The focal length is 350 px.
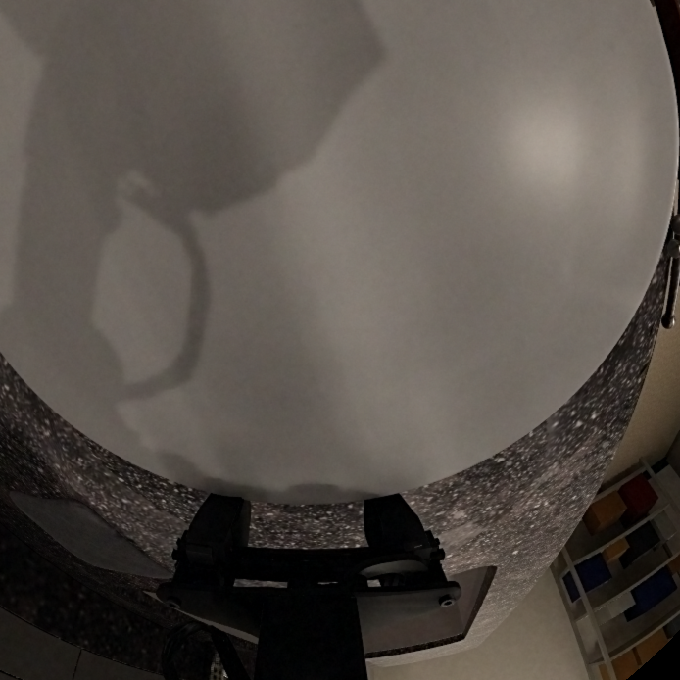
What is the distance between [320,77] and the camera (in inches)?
2.69

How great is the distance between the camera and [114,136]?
0.07 meters

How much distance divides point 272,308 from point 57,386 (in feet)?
0.30

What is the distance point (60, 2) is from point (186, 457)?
6.47 inches

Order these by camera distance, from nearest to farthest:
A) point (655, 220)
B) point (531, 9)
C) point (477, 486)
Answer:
1. point (531, 9)
2. point (655, 220)
3. point (477, 486)

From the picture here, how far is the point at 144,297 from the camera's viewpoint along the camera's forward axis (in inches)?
3.73

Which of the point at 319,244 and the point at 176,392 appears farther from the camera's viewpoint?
the point at 176,392

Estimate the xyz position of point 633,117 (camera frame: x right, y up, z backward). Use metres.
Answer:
(0.098, 0.065, -0.068)

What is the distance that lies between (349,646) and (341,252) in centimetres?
11.2

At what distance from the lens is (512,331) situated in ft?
0.36

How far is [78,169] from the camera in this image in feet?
0.23

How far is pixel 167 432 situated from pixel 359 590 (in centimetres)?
8.8

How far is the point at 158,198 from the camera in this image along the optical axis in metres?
0.08

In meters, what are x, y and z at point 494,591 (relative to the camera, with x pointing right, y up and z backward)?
(0.201, -0.329, -0.343)

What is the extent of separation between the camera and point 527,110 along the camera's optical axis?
7.3 cm

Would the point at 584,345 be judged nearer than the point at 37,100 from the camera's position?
No

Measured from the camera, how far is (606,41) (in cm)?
5.6

